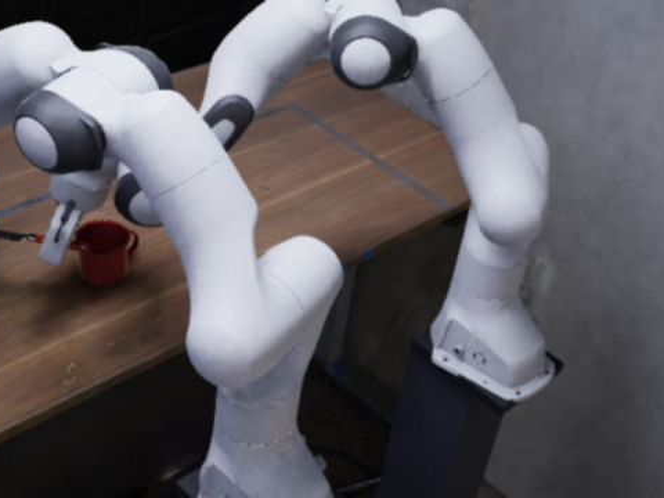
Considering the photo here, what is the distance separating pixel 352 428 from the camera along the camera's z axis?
9.258ft

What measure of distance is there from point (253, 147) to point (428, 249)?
56.3 centimetres

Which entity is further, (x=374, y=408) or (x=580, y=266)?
(x=374, y=408)

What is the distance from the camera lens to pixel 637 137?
2024mm

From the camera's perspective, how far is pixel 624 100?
6.616ft

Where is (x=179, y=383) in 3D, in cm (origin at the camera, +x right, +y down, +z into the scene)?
(-41.5, 36.7, 287.4)

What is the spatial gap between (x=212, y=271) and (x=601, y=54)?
1.098m

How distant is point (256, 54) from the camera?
1478 mm

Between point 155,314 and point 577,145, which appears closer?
point 155,314

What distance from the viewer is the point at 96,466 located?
2.619 metres

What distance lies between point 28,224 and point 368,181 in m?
0.687

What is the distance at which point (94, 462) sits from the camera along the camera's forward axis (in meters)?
2.629

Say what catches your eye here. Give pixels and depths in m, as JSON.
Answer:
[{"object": "red cup", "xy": [104, 266], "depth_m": 1.808}, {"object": "knife", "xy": [4, 233], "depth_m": 1.718}]

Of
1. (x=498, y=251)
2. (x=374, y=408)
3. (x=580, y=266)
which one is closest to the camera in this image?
(x=498, y=251)

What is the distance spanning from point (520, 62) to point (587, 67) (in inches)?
6.39

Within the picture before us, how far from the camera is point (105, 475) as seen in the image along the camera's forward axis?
260.2cm

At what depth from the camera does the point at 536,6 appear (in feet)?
6.870

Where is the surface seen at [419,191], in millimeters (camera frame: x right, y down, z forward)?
(183, -120, 2188)
